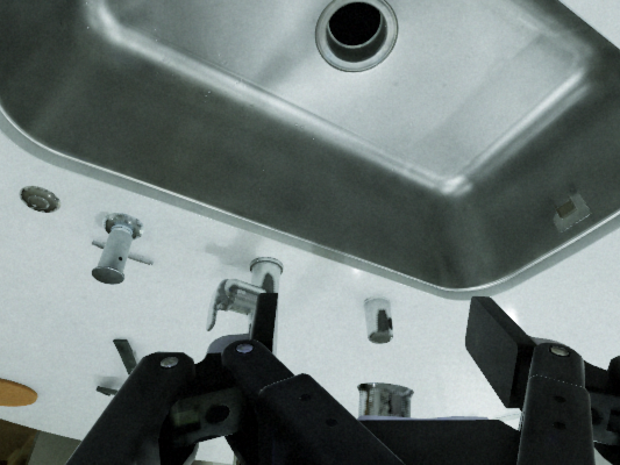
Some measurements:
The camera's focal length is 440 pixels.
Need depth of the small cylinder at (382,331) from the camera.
0.690 meters
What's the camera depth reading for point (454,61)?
0.665 meters
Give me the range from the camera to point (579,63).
0.659 meters
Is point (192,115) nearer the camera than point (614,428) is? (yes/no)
no
